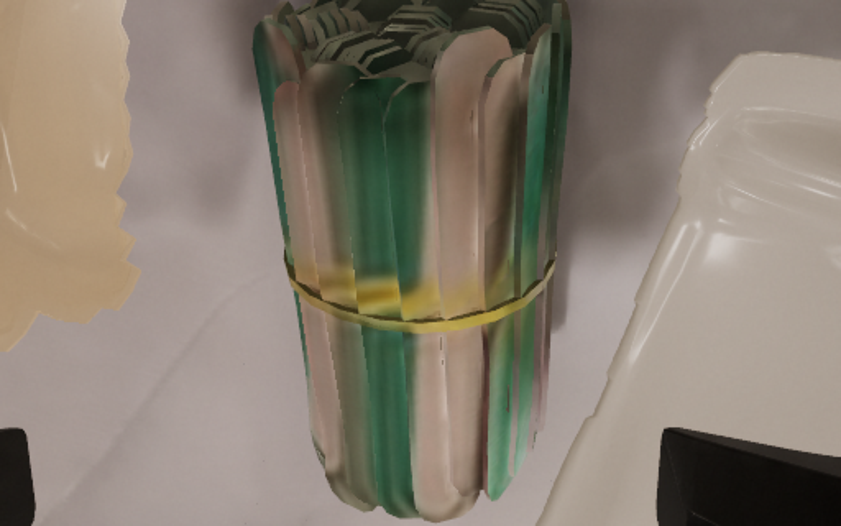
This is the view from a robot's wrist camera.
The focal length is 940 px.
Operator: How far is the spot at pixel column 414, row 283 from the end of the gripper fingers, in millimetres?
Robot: About 41 mm
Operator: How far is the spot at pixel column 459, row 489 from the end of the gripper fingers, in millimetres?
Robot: About 64 mm
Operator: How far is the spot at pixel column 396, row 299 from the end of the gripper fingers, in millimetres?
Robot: About 41 mm
